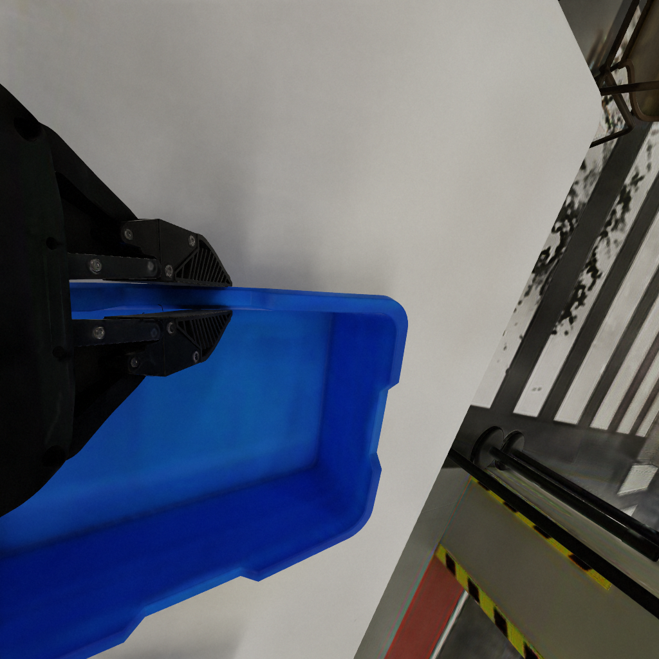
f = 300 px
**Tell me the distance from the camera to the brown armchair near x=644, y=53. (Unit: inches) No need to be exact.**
38 inches

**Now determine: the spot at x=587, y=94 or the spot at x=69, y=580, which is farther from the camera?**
the spot at x=587, y=94

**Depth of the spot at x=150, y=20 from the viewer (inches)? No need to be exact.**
7 inches

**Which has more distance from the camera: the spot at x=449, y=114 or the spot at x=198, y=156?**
the spot at x=449, y=114

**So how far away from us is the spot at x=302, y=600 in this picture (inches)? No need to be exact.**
16 inches

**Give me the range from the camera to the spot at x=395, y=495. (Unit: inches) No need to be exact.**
18 inches

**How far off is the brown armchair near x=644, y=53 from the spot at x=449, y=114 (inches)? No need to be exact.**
51 inches

